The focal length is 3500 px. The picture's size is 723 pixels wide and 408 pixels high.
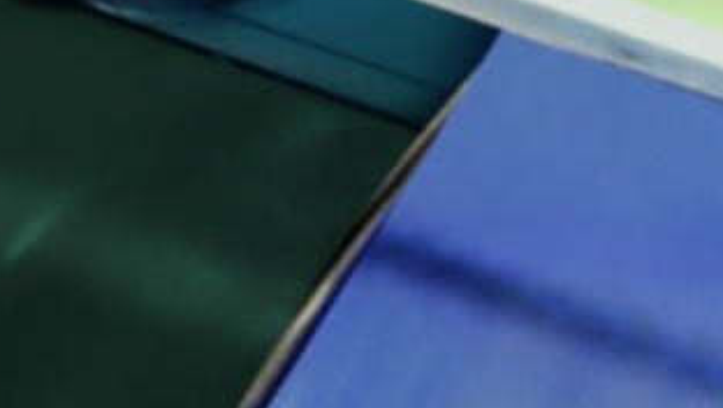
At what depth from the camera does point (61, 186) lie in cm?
248.7

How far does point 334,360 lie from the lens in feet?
7.352

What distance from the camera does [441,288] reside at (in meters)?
2.280

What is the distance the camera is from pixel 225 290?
2.415m

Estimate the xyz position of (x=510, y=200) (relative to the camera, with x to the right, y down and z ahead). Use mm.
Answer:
(100, -2, 2330)

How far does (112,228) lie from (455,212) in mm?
273

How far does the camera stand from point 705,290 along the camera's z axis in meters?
2.279

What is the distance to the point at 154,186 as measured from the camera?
2.489 meters

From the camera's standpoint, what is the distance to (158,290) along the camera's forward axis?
2.414 metres

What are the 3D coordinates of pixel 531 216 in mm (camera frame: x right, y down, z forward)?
(113, 8, 2321)

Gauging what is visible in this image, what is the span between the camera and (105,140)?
2.523 metres

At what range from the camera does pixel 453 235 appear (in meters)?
2.310

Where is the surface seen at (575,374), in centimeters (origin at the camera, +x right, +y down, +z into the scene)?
(13.7, 10.9, 223.2)
